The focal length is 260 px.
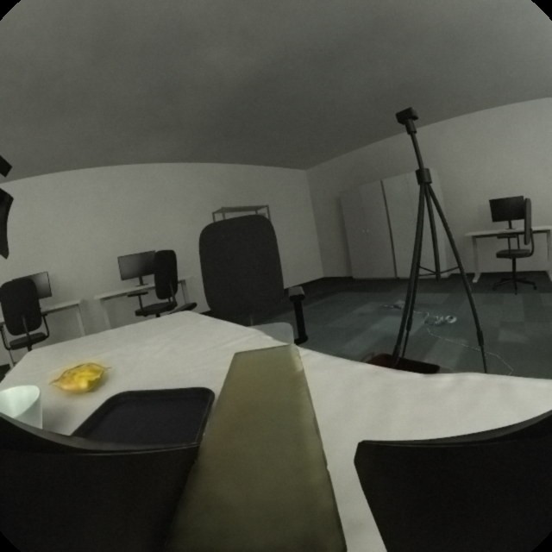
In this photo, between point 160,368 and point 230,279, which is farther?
point 230,279

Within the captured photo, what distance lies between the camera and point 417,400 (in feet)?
0.67

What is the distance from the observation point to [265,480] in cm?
4.9

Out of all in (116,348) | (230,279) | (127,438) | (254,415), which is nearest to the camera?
(254,415)

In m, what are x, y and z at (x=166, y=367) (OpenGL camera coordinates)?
(-0.185, -0.155, -0.391)

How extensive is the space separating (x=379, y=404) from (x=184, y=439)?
19.0 cm

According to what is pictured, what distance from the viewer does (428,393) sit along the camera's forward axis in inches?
8.21

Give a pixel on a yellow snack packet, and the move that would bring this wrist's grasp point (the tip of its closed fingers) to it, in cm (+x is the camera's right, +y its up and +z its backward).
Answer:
(83, 375), offset (-29.3, -8.7, -21.9)

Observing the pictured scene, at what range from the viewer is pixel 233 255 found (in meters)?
1.45

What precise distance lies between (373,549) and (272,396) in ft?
0.38

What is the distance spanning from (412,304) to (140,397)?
49.71 inches

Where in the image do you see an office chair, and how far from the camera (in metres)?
(243, 279), 1.438 metres

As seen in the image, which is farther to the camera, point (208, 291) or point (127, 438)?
point (208, 291)

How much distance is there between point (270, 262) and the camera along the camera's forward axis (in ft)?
4.70

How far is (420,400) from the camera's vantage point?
203 mm

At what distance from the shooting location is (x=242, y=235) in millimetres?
1450

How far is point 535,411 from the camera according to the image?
11.7cm

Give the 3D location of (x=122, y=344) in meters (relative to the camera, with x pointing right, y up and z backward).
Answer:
(-0.385, -0.172, -0.554)

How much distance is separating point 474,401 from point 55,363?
0.76 metres
